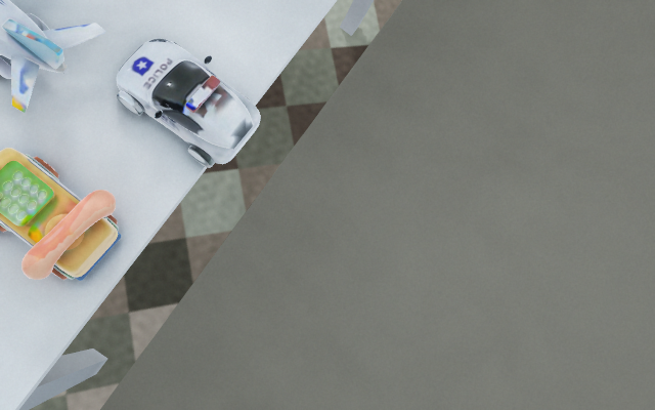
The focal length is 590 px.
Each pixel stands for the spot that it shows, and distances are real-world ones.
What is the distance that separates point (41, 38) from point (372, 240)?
1.113m

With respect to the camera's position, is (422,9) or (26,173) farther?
(422,9)

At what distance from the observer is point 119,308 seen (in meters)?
1.344

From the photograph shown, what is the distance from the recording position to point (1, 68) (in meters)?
0.532

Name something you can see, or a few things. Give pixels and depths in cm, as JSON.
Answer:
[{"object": "white toy police car", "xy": [178, 104], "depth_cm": 52.5}, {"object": "toy airplane", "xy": [20, 31], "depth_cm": 49.3}]

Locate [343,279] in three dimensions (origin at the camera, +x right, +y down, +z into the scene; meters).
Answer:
(0.040, 0.185, 1.477)

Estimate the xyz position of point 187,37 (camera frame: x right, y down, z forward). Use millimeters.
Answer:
(-143, -171, 605)

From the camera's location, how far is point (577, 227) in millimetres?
1662

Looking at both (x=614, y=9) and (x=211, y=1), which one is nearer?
(x=211, y=1)

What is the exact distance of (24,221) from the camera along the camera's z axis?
0.470 meters

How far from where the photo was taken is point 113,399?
130.4 cm

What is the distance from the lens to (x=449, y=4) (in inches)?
67.34

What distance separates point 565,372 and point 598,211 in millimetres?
463

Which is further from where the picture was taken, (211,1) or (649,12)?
(649,12)

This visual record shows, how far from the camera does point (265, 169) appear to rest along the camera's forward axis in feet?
4.879

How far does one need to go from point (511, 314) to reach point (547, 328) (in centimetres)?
11.0

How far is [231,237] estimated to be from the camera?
1434 millimetres

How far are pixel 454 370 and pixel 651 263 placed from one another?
684mm
